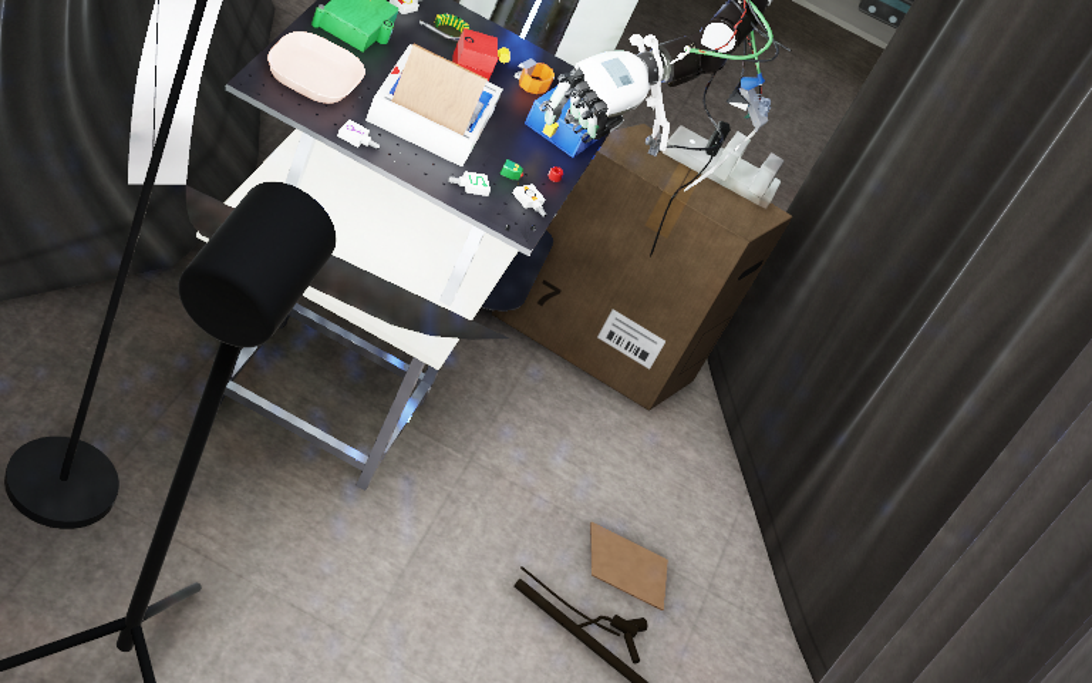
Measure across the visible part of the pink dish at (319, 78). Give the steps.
True size ≈ 13.2 cm
Edges: (274, 47), (355, 87)
Size in pixels = √((355 − 274)² + (87 − 47)²) = 90 px
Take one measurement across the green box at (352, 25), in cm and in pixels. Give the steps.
True size ≈ 12.4 cm
Edges: (312, 25), (393, 25)
Size in pixels = 393 − 312 = 81 px
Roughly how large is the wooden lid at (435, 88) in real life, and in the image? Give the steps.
True size ≈ 11.5 cm
Edges: (402, 72), (474, 107)
Size in pixels = √((474 − 402)² + (107 − 72)²) = 80 px
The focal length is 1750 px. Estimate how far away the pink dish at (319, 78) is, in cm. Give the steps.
Distance = focal length × true size ÷ size in pixels = 1750 × 13.2 ÷ 90 = 256.7 cm
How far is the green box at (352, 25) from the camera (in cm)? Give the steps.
Distance = focal length × true size ÷ size in pixels = 1750 × 12.4 ÷ 81 = 267.9 cm
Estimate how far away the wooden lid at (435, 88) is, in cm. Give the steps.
Distance = focal length × true size ÷ size in pixels = 1750 × 11.5 ÷ 80 = 251.6 cm
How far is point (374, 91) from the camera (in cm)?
263.5
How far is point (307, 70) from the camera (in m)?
2.607
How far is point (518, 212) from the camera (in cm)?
255.3
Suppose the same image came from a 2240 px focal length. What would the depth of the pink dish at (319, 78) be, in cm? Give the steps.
Distance = focal length × true size ÷ size in pixels = 2240 × 13.2 ÷ 90 = 328.5 cm
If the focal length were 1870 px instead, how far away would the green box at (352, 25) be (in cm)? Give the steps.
Distance = focal length × true size ÷ size in pixels = 1870 × 12.4 ÷ 81 = 286.3 cm
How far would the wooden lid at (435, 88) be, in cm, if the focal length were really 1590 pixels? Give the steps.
Distance = focal length × true size ÷ size in pixels = 1590 × 11.5 ÷ 80 = 228.6 cm
